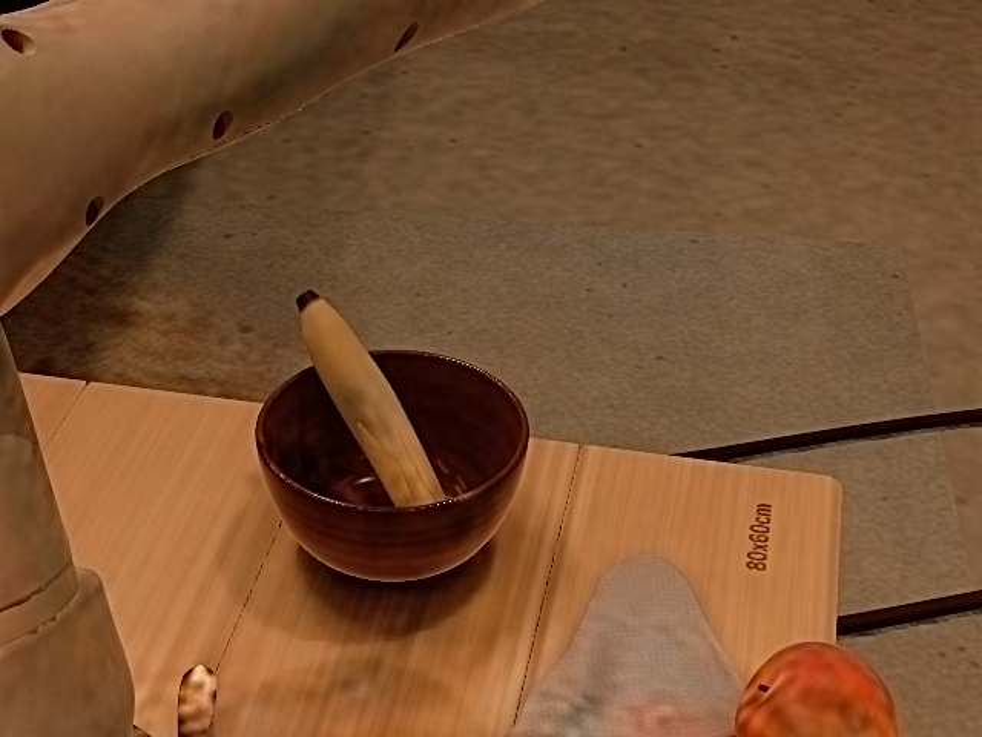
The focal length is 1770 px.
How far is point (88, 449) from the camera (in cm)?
101.8
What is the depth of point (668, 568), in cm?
92.9
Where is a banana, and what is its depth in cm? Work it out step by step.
Position in the image: (398, 456)
Endpoints: (342, 415), (391, 386)
Size in pixels = √((391 − 342)² + (415 − 386)²) = 57 px
Real size ≈ 3.0 cm
Distance from the camera = focal length × real size ÷ size in pixels = 1770 × 3.0 ÷ 57 = 93.2 cm
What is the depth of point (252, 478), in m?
1.00
